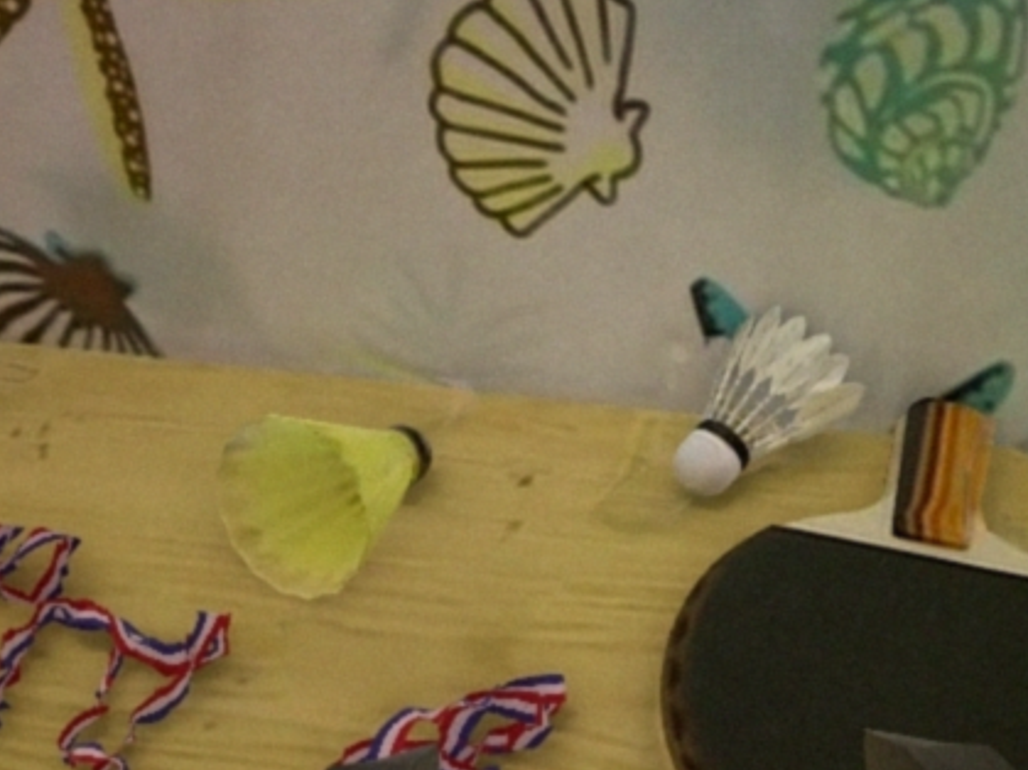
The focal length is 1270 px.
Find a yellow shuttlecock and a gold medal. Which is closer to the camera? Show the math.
Yellow shuttlecock: at (290, 521), depth ≈ 49.8 cm
Gold medal: at (460, 758), depth ≈ 41.5 cm
Depths: 41.5 < 49.8
Closer: gold medal
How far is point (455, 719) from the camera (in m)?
0.419
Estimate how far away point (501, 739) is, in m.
0.415
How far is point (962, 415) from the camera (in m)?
0.540
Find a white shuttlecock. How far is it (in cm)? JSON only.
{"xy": [783, 366], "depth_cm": 52.6}
